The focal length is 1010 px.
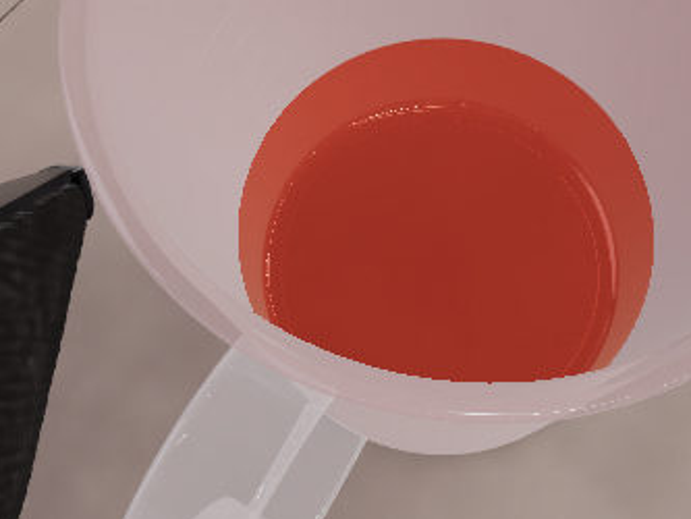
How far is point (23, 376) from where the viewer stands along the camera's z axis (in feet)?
0.301

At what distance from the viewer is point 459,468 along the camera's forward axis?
0.173 meters

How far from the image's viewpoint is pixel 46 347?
0.097 m

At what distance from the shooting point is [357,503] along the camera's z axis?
0.566ft

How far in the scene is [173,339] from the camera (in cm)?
18.1
